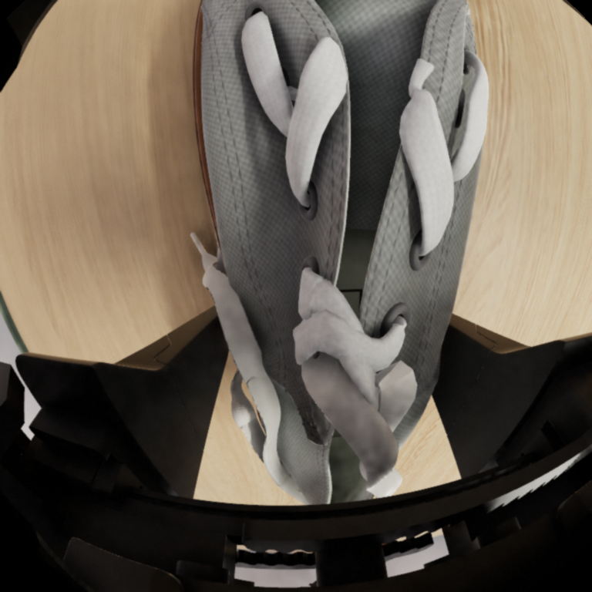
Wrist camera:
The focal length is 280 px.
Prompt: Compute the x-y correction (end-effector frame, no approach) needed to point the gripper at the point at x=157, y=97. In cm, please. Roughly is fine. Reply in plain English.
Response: You'd go 7 cm to the left and 10 cm up.

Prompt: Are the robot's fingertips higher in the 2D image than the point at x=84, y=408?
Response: Yes.

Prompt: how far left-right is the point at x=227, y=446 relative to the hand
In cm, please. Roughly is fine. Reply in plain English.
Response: Around 7 cm to the left.

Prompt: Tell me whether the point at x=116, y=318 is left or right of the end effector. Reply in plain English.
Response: Hmm, left.

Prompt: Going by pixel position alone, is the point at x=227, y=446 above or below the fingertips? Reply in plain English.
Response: The point at x=227, y=446 appears below the fingertips in the photo.

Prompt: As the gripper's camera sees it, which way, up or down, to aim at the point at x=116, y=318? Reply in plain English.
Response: Shift down.

